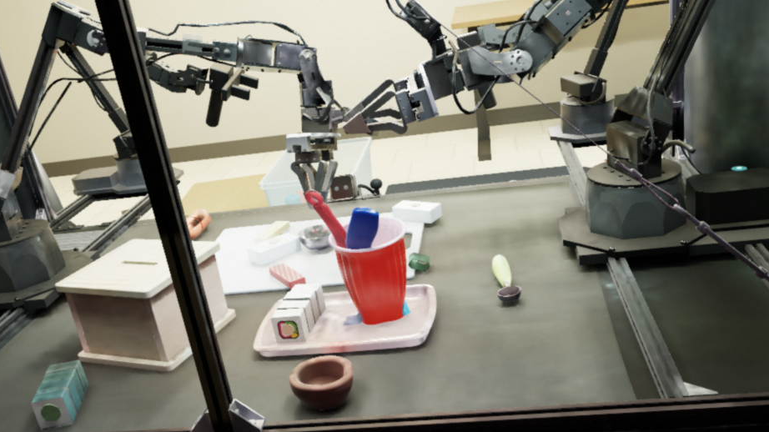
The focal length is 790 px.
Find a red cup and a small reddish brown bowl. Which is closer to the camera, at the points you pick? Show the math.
Red cup: pixel (385, 284), depth ≈ 94.7 cm
Small reddish brown bowl: pixel (331, 389), depth ≈ 80.7 cm
Comparison: 80.7 < 94.7
Closer: small reddish brown bowl
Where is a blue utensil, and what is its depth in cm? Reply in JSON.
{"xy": [358, 233], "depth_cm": 89.9}
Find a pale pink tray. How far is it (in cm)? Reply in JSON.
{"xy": [384, 335], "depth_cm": 95.4}
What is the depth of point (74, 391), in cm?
90.1
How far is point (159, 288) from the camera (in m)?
0.93
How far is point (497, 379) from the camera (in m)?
0.83
